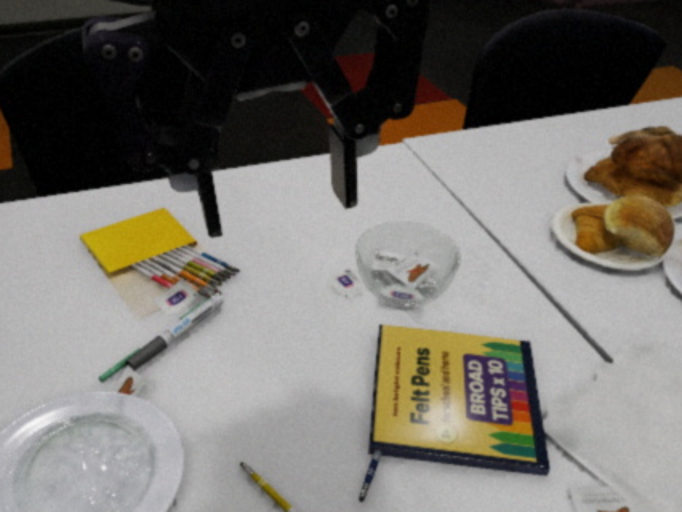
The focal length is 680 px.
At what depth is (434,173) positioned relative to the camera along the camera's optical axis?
3.476ft

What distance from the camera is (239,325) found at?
0.770 m

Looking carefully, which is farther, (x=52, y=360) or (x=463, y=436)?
(x=52, y=360)

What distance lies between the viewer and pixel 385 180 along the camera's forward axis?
103.5 cm

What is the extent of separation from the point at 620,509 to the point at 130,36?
574 millimetres

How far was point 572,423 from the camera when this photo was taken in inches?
26.78

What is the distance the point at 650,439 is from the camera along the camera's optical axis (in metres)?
0.671

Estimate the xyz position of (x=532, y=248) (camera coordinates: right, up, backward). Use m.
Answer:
(0.253, 0.009, -0.917)

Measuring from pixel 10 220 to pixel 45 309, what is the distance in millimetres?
204

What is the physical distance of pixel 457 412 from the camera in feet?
2.196

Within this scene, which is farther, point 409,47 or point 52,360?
point 52,360

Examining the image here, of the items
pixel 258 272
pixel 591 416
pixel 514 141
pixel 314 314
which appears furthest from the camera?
pixel 514 141

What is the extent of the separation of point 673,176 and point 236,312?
0.643 m

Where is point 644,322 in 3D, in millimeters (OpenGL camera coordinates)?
(353, -78, -815)

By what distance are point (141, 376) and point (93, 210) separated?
333 mm

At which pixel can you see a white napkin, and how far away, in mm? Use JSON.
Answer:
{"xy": [641, 407], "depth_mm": 703}

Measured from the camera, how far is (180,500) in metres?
0.593

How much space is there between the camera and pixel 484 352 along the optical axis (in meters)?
0.733

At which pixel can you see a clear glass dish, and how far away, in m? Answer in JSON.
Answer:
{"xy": [50, 482], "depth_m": 0.562}
